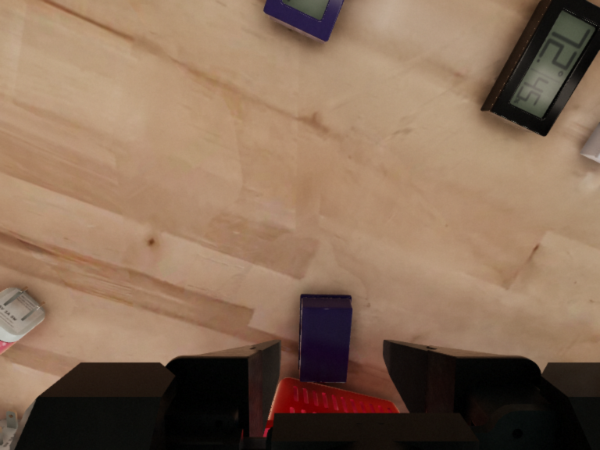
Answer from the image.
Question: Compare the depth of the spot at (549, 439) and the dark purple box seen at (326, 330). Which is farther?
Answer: The dark purple box seen at (326, 330)

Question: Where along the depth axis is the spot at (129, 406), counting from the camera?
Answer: 91 mm

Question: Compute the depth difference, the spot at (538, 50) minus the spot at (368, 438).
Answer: 81 mm

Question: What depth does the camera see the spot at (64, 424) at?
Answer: 88 mm

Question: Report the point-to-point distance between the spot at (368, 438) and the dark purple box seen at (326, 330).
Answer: 130 mm

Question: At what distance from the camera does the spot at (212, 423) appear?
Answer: 109 mm

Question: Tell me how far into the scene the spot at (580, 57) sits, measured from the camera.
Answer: 162 mm

